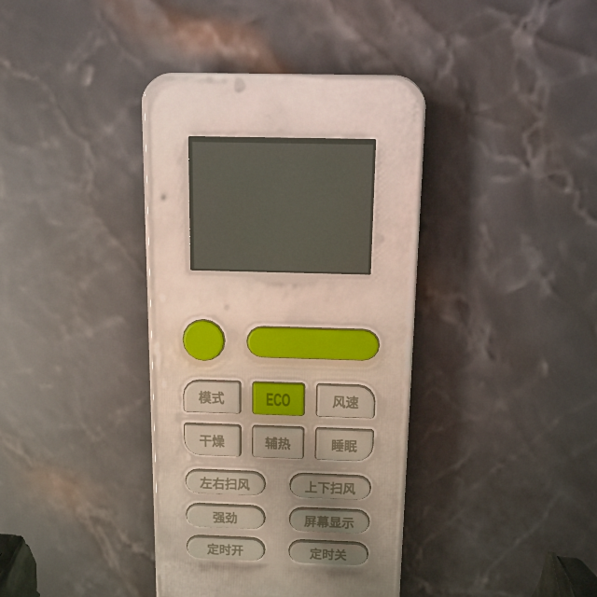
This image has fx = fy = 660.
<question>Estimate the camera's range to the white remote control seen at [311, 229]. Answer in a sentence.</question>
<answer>The distance from the camera to the white remote control seen at [311, 229] is 132 mm.</answer>
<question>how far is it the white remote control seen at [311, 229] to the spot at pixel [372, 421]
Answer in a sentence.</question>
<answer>The estimated distance from the spot at pixel [372, 421] to the white remote control seen at [311, 229] is 42 mm.</answer>
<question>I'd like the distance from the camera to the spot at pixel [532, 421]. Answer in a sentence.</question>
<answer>The spot at pixel [532, 421] sits 156 mm from the camera.</answer>
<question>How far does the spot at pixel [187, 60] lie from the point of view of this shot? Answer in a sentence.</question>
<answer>The camera sees the spot at pixel [187, 60] at a depth of 144 mm.</answer>
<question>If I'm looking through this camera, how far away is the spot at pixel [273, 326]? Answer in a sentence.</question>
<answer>The estimated depth of the spot at pixel [273, 326] from the camera is 136 mm.</answer>
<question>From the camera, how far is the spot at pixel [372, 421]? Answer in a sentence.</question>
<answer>The camera sees the spot at pixel [372, 421] at a depth of 139 mm.</answer>
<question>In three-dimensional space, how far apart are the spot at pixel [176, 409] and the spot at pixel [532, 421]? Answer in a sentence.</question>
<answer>The Euclidean distance from the spot at pixel [176, 409] to the spot at pixel [532, 421] measures 82 mm.</answer>
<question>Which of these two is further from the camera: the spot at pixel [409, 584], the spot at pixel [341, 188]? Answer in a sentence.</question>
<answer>Of the spot at pixel [409, 584] and the spot at pixel [341, 188], the one farther from the camera is the spot at pixel [409, 584].</answer>
